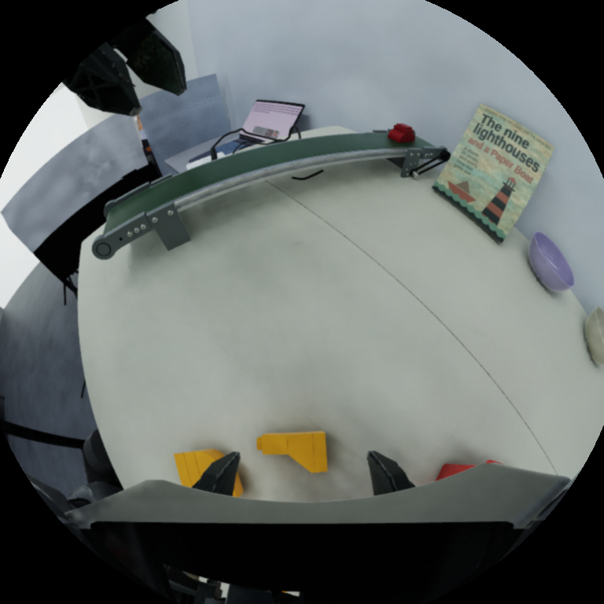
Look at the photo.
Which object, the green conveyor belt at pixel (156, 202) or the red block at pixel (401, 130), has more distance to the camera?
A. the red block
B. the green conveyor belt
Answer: A.
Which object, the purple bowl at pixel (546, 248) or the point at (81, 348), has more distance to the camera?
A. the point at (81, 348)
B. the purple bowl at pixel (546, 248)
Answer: B.
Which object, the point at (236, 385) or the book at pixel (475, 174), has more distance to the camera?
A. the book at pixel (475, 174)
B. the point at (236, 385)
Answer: A.
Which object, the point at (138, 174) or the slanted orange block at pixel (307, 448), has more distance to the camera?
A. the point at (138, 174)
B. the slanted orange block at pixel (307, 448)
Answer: A.
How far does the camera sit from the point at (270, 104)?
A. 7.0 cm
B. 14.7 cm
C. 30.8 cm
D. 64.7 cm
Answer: D.
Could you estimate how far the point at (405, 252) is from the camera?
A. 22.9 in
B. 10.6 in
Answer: B.
